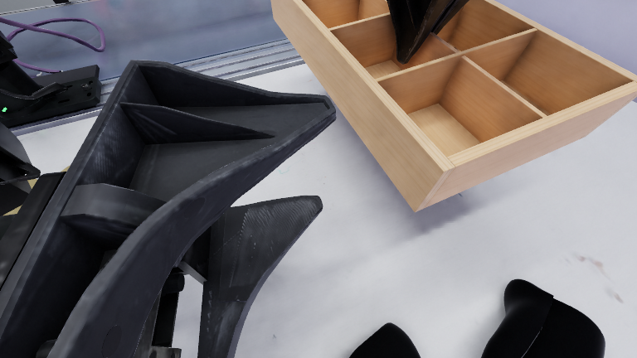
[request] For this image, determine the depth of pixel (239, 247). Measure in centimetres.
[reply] 16.7 cm
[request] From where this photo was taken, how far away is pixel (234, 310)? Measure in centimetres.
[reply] 14.7 cm
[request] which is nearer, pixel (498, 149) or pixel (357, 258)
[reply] pixel (498, 149)
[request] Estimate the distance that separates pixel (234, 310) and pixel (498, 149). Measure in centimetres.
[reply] 17.4 cm
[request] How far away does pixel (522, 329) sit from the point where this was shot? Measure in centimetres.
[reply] 16.9 cm
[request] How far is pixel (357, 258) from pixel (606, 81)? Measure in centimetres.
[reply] 22.8 cm
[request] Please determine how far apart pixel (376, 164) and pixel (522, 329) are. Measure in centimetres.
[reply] 20.4 cm
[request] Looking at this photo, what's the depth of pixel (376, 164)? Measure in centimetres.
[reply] 32.2 cm
